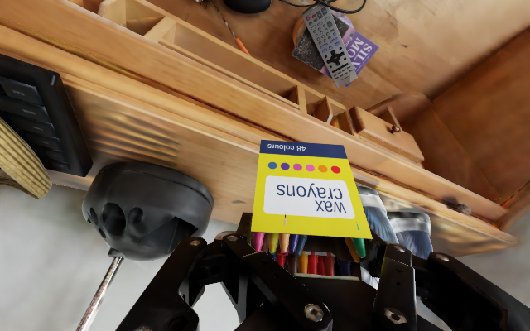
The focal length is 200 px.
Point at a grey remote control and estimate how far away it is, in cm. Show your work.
Position in the image: (339, 58)
Opposite edges: (311, 5), (350, 82)
Size in the image = √((350 − 311)² + (82 − 5)²) = 86 px
True size ≈ 18.9 cm
Depth = focal length × true size ÷ size in the image = 200 × 18.9 ÷ 86 = 44.0 cm
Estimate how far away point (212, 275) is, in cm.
10.3
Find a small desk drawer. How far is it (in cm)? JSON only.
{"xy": [410, 151], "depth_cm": 48.7}
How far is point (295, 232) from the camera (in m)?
0.122
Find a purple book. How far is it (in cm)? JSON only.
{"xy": [355, 42], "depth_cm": 44.9}
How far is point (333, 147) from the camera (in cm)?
17.0
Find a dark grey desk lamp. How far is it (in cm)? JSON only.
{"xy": [122, 198], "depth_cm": 23.1}
